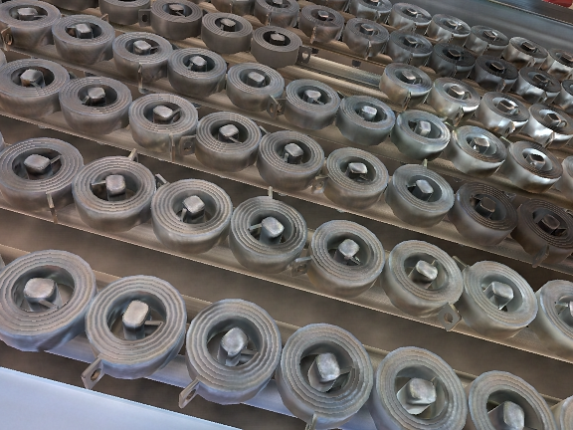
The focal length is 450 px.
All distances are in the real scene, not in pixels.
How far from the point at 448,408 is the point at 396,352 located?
0.016 m

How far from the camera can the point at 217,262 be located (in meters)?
0.124

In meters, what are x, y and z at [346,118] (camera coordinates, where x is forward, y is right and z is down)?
(0.165, 0.022, -0.035)

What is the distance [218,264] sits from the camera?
0.408 ft

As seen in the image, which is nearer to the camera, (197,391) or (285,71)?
(197,391)

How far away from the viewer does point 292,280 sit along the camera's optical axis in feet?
0.407

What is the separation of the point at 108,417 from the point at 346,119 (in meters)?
0.123

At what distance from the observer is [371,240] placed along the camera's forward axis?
0.418ft

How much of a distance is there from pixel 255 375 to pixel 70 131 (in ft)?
0.332

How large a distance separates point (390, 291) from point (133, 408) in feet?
0.234

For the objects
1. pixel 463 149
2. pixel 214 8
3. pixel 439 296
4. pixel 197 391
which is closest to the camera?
pixel 197 391

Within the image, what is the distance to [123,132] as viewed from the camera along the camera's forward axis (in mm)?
147

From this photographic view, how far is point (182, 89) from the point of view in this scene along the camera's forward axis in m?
0.166

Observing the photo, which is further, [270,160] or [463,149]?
[463,149]

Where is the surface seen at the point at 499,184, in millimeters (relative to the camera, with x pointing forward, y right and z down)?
(171, 81, -12)

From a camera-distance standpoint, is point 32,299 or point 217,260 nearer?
point 32,299

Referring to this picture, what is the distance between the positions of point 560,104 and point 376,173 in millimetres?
132

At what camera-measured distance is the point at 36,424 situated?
0.074m

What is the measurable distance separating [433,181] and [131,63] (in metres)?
0.113

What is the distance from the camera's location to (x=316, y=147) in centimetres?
15.0

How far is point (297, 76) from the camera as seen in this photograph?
193mm

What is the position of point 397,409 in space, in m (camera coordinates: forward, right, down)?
(0.097, 0.024, 0.042)

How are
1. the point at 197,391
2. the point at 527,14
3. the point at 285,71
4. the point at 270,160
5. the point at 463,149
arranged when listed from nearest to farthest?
the point at 197,391 → the point at 270,160 → the point at 463,149 → the point at 285,71 → the point at 527,14
